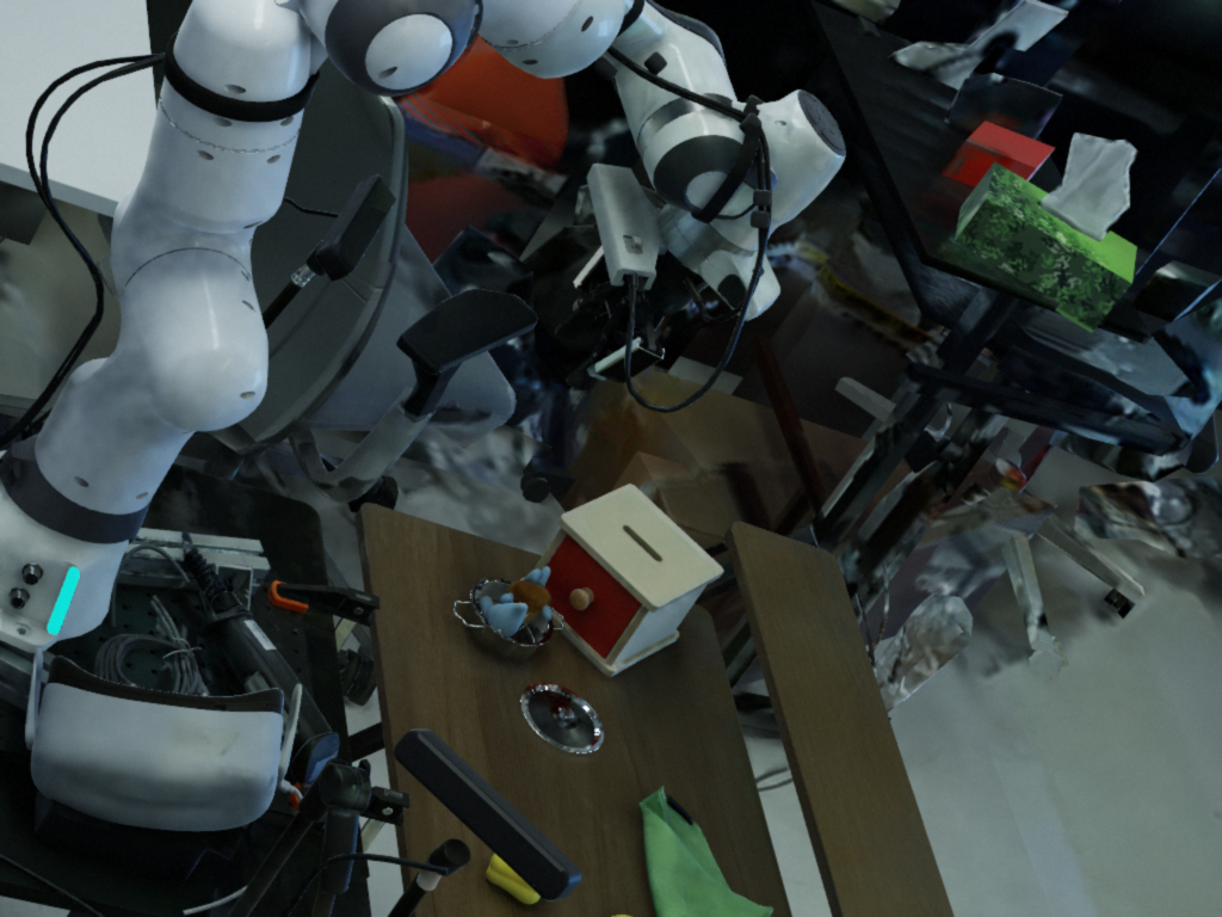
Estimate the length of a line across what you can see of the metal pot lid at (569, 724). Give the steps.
Actual size ≈ 9.9 cm
Endpoints: (529, 685), (595, 750)
Size in pixels = √((595 − 529)² + (750 − 685)²) = 93 px
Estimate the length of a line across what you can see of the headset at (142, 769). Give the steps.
Actual size ≈ 22.4 cm
Endpoints: (31, 754), (294, 790)
Size in pixels = √((294 − 31)² + (790 − 754)²) = 265 px
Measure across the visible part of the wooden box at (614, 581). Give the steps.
Actual size ≈ 18.2 cm
Endpoints: (564, 636), (672, 520)
Size in pixels = √((672 − 564)² + (636 − 520)²) = 158 px
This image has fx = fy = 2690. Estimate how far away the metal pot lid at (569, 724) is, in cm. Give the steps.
Depth = focal length × actual size ÷ size in pixels = 2690 × 9.9 ÷ 93 = 286.4 cm
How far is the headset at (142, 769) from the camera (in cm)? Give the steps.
Depth = focal length × actual size ÷ size in pixels = 2690 × 22.4 ÷ 265 = 227.4 cm
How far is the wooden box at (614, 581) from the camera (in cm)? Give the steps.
Depth = focal length × actual size ÷ size in pixels = 2690 × 18.2 ÷ 158 = 309.9 cm
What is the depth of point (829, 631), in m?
2.964
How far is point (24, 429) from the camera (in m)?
2.254
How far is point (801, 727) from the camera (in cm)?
279.4
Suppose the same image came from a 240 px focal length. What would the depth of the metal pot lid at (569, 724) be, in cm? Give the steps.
Depth = focal length × actual size ÷ size in pixels = 240 × 9.9 ÷ 93 = 25.5 cm
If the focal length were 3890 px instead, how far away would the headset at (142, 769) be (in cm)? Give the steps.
Depth = focal length × actual size ÷ size in pixels = 3890 × 22.4 ÷ 265 = 328.8 cm
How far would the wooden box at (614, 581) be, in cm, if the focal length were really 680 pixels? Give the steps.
Depth = focal length × actual size ÷ size in pixels = 680 × 18.2 ÷ 158 = 78.3 cm
